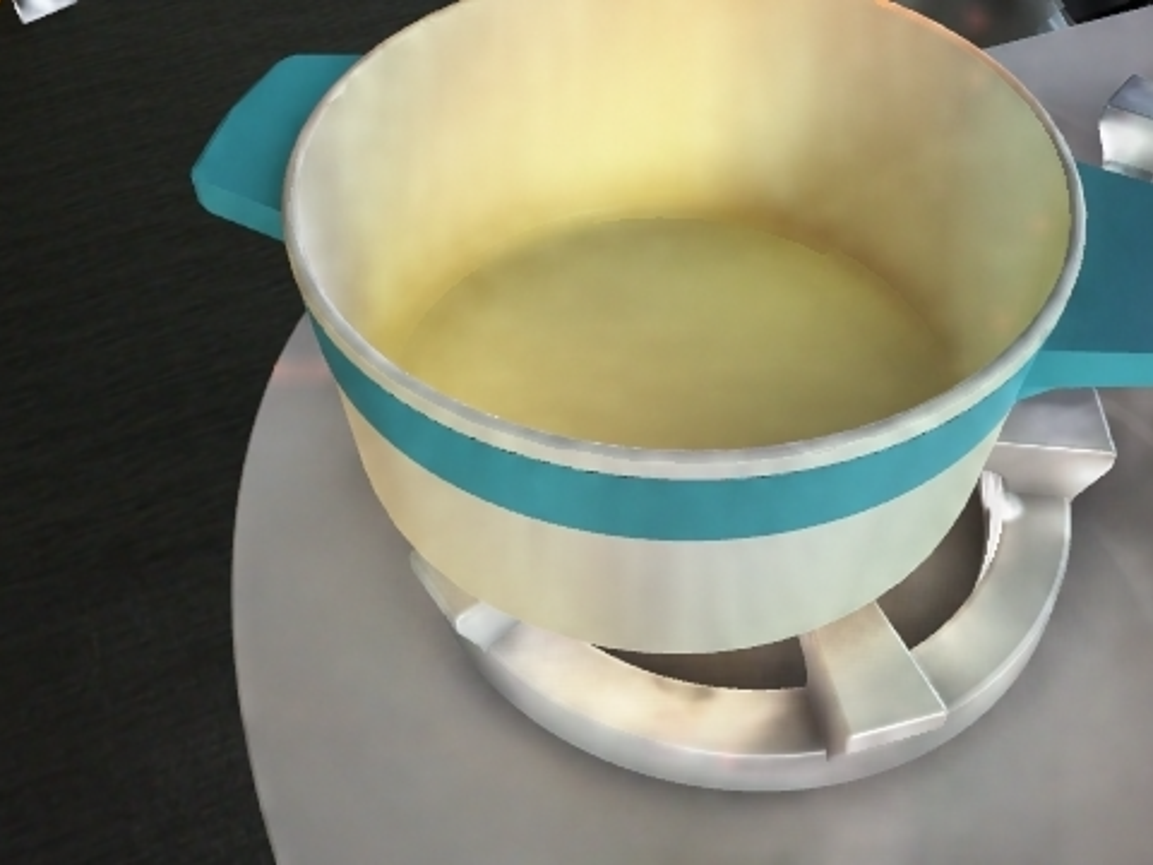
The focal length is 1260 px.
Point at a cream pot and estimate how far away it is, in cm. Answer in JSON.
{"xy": [515, 236], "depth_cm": 27.3}
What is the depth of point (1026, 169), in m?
0.211
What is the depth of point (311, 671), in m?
0.240
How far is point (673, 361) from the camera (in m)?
0.253
